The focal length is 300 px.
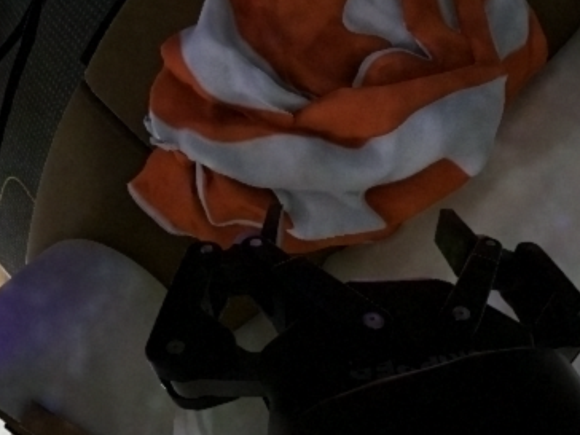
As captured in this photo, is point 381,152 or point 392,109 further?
point 381,152

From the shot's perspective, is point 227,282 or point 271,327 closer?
point 227,282

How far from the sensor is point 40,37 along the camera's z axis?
68.0cm

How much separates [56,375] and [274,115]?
367mm

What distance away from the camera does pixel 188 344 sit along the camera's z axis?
68mm

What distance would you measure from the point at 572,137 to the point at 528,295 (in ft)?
0.853

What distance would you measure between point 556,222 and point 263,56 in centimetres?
31.3

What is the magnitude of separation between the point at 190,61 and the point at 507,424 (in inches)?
11.02

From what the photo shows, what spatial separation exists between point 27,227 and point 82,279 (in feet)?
4.091

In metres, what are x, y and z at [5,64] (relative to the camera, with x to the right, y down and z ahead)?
(-1.259, -0.594, 0.725)

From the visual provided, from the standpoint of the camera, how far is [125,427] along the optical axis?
26.3cm

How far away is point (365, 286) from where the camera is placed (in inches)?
3.64

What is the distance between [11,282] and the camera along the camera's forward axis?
0.302 meters

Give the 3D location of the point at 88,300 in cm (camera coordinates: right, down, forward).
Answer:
(-28.1, 12.1, 33.7)

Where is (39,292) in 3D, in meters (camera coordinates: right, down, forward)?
(-0.343, 0.112, 0.295)

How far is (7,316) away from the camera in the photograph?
0.780 feet

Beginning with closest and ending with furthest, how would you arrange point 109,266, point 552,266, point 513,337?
1. point 513,337
2. point 552,266
3. point 109,266

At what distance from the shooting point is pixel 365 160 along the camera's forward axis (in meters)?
0.225

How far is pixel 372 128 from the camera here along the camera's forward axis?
0.202 meters

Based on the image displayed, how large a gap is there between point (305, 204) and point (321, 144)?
0.225 ft

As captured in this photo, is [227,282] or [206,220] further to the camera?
[206,220]

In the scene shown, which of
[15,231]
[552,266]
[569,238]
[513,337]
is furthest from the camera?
[15,231]

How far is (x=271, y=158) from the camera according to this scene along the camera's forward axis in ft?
0.806
